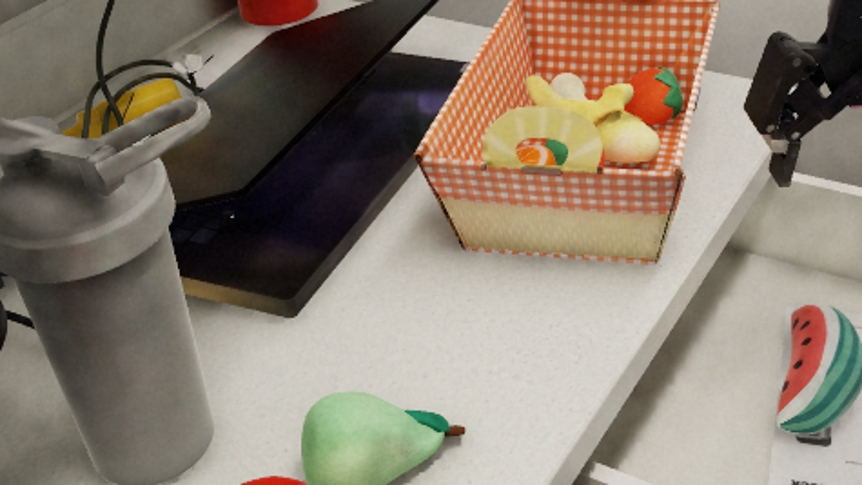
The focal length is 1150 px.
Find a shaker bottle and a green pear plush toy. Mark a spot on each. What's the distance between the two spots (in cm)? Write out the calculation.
Shaker bottle: pixel (120, 375), depth ≈ 63.3 cm
Green pear plush toy: pixel (358, 451), depth ≈ 63.8 cm
Offset in the image plane ≈ 13.7 cm
Depth offset = 63.8 - 63.3 = 0.5 cm
Total distance = √(offset in the image plane² + depth offset²) = √(13.7² + 0.5²) = 13.7 cm
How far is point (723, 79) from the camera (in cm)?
104.7
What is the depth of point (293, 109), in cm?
86.9
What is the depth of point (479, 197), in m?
0.808
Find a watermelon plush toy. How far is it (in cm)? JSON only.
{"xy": [821, 362], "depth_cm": 88.7}
